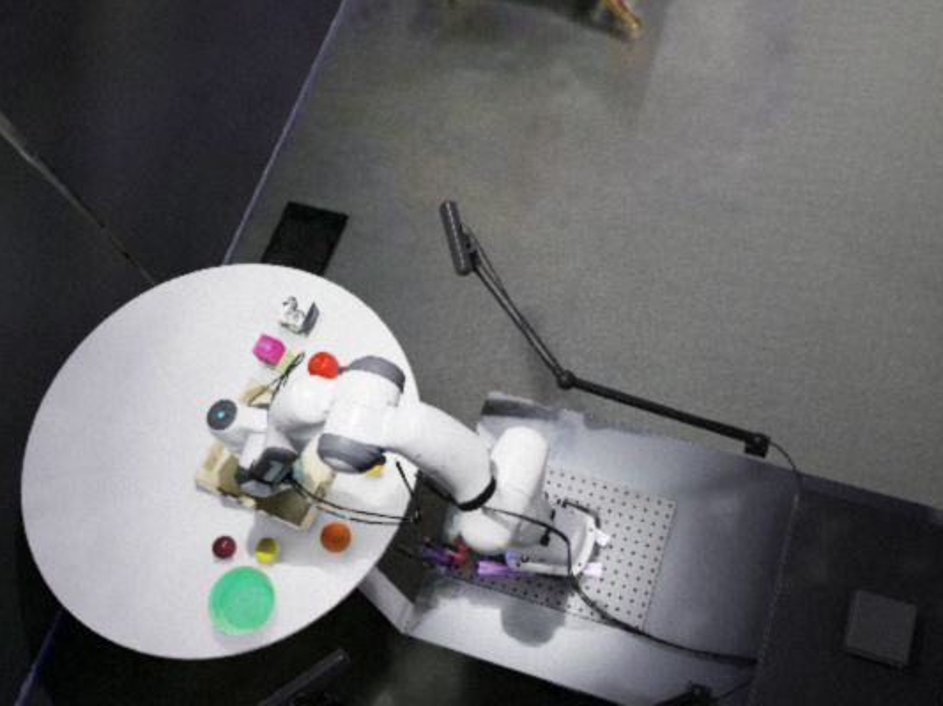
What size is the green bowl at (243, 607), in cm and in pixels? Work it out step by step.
True span ≈ 15.0 cm
Opposite edges: (241, 566), (241, 634)
Span in pixels = 634 - 566 = 68 px
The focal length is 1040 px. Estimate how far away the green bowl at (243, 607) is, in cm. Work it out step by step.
Distance from the camera = focal length * true span / span in pixels = 1040 * 15.0 / 68 = 229.4 cm
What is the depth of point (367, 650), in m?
3.064
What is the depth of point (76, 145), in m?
2.746
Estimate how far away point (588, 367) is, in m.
3.347
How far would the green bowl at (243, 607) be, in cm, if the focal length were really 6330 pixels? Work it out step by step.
Distance from the camera = focal length * true span / span in pixels = 6330 * 15.0 / 68 = 1396.3 cm
